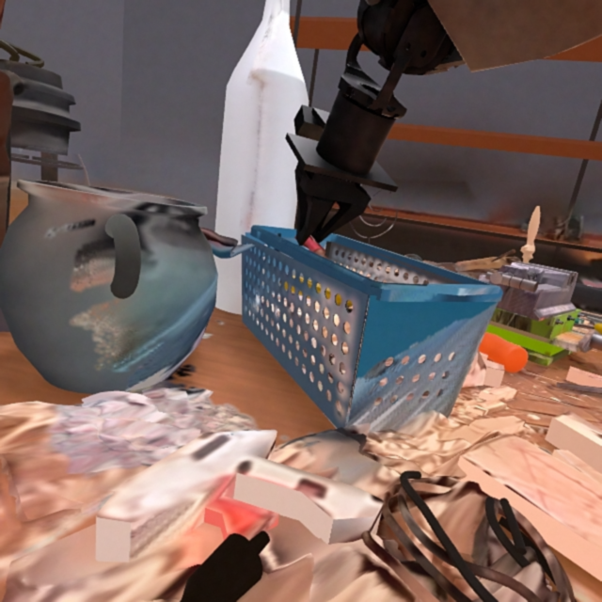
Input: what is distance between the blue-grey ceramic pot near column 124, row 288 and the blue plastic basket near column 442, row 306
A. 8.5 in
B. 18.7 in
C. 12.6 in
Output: A
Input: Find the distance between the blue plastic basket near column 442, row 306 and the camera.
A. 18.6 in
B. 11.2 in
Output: B
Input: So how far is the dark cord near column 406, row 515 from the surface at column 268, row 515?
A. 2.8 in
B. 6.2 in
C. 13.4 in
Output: A
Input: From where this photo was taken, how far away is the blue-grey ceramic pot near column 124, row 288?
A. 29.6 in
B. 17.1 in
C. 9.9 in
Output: C
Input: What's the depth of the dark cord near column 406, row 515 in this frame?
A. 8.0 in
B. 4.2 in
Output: A
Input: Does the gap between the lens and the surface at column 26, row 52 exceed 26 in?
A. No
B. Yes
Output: A
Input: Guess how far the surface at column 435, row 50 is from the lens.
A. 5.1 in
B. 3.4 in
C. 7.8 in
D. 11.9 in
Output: D
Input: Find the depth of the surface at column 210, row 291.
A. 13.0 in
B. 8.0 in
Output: A
